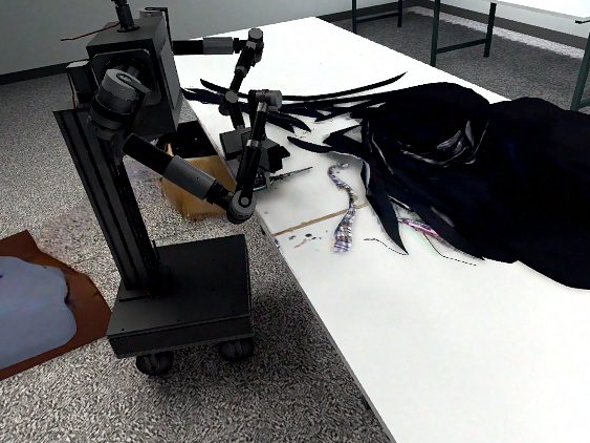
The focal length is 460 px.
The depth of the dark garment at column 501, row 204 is 4.3 ft.
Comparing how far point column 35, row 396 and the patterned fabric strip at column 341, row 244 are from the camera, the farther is point column 35, row 396.
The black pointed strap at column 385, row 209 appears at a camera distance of 4.4 ft.
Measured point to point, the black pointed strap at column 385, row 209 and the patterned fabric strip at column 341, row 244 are 0.7 ft apart.
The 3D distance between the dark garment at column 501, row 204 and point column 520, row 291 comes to 1.1 ft.
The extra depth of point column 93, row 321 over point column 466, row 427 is 4.9 ft.
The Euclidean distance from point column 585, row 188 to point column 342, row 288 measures 2.3 ft.
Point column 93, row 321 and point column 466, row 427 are 6.5 ft apart.
